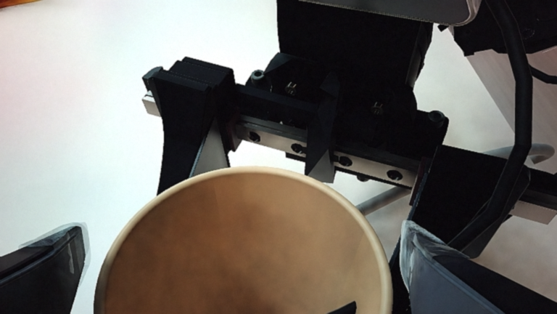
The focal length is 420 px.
Operator: How much further from the lens than pixel (502,22) is pixel (3,169)?
Robot: Around 16.0cm, I think.
Operator: How much further from the lens than pixel (388,156) is pixel (9,94)?
Robot: Around 16.6cm, I think.
Operator: How much further from the lens than pixel (449,149) is pixel (59,153)?
Robot: Around 15.4cm, I think.
